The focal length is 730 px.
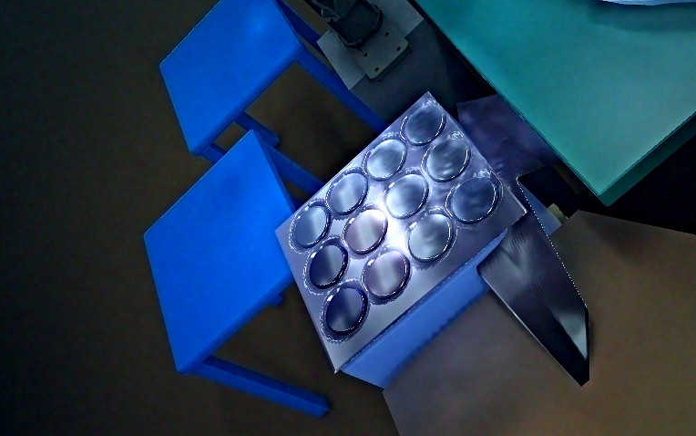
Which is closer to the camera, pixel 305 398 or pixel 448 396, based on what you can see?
pixel 448 396

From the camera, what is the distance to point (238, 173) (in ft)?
5.24

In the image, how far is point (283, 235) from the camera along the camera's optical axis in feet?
3.37

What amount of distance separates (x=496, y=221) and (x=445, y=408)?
219 mm

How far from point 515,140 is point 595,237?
18.2 cm

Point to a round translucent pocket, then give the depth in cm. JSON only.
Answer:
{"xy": [438, 237], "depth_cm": 86.7}

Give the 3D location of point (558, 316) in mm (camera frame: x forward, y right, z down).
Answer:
(759, 220, 102)

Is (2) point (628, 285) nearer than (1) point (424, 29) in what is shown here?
Yes

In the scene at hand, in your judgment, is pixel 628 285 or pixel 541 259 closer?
pixel 628 285

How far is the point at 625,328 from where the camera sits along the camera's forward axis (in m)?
0.72

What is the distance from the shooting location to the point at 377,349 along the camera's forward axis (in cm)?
87.8

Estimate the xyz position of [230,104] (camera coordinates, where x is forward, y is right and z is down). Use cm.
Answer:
(173.2, -28.1, -27.0)

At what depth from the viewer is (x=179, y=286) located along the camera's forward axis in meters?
1.56

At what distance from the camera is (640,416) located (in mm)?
673

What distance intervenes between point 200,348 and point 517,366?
81.2cm

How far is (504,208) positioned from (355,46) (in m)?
0.34

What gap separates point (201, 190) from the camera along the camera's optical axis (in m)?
1.66

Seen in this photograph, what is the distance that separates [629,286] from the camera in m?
0.73
